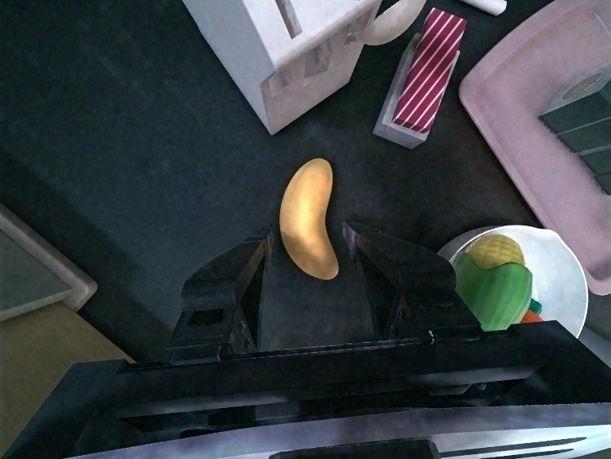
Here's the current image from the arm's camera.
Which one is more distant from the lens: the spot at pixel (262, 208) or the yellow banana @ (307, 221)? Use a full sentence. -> Out of the spot at pixel (262, 208) and the yellow banana @ (307, 221), the one further from the camera is the spot at pixel (262, 208).
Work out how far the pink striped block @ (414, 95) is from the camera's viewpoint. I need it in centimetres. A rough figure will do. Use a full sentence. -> In this image, the depth of the pink striped block @ (414, 95) is roughly 14 cm.
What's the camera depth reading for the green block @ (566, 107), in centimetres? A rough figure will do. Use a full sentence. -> The distance between the camera and the green block @ (566, 107) comes out to 15 cm.
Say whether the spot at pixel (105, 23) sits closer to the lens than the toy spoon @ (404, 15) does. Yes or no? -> No.
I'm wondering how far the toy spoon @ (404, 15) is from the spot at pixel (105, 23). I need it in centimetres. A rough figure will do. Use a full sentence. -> The direct distance between the spot at pixel (105, 23) and the toy spoon @ (404, 15) works out to 22 cm.
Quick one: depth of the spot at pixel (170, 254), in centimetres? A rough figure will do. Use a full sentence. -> Seen from the camera, the spot at pixel (170, 254) lies at a depth of 17 cm.
